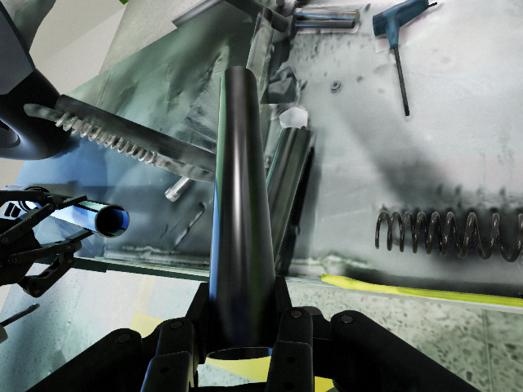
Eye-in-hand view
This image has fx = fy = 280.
What is the distance that the fingertips are from the dark coil spring? Report lengths in millimetres. -> ~174 mm
What is the separation between the fingertips and the small silver pin? Report lengths in millimetres. -> ~300 mm
What is the lateral distance, with direction, from the gripper tips to the chrome tube seen at <118, 218>? Report lengths in millimetres. -> 179 mm to the left
How far ahead, along the approach direction, is the chrome tube seen at <118, 218> from the gripper fingers? Report lengths in millimetres. -> ~222 mm
